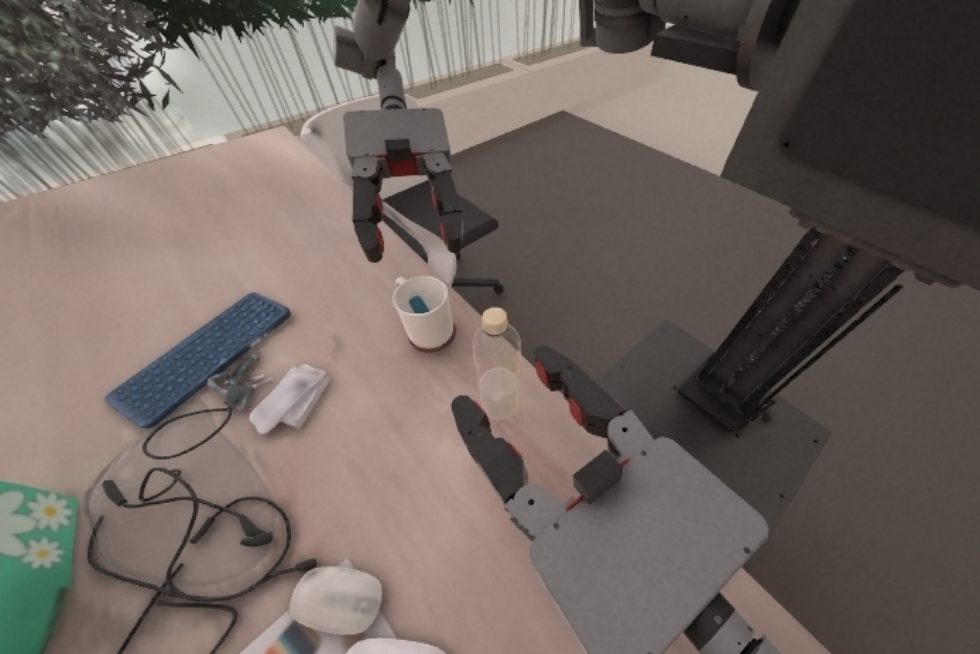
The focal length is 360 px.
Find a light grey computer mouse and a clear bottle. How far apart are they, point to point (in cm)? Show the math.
Light grey computer mouse: at (349, 605), depth ≈ 40.3 cm
Clear bottle: at (502, 389), depth ≈ 48.9 cm
Gap in the image plane ≈ 28.2 cm
Depth gap = 48.9 - 40.3 = 8.6 cm
Distance = sqrt(gap in the image plane^2 + depth gap^2) = sqrt(28.2^2 + 8.6^2) = 29.5 cm
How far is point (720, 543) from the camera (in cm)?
29.1
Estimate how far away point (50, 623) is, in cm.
40.5
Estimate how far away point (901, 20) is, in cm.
26.1
